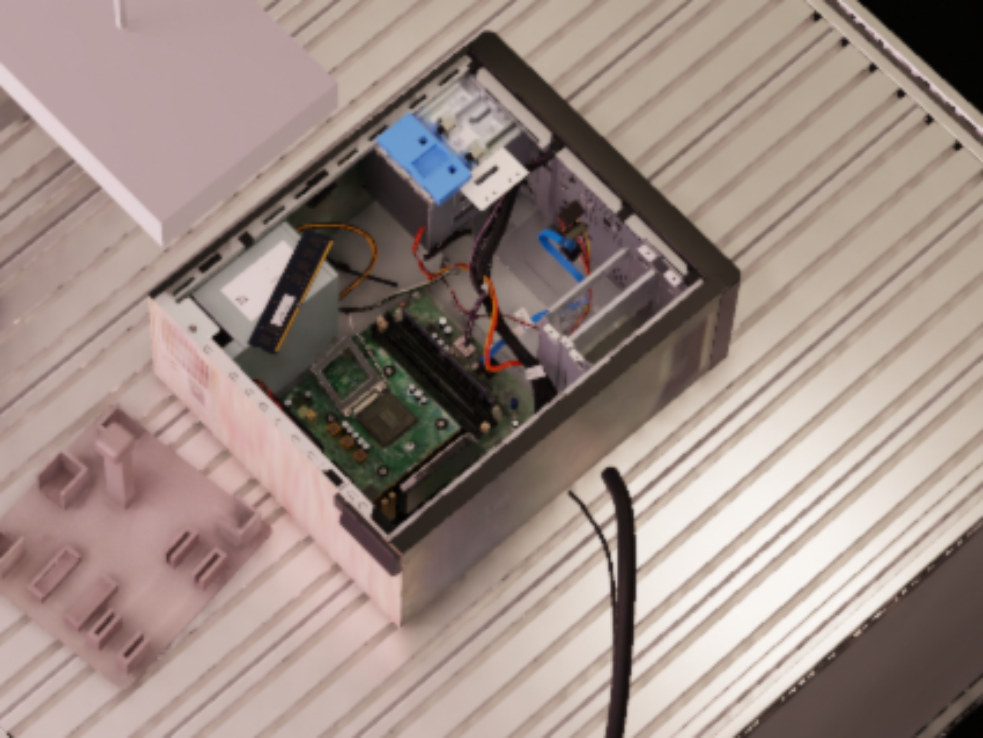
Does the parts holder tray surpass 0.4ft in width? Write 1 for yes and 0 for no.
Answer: 1
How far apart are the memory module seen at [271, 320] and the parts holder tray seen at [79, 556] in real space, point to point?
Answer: Approx. 1.0ft.
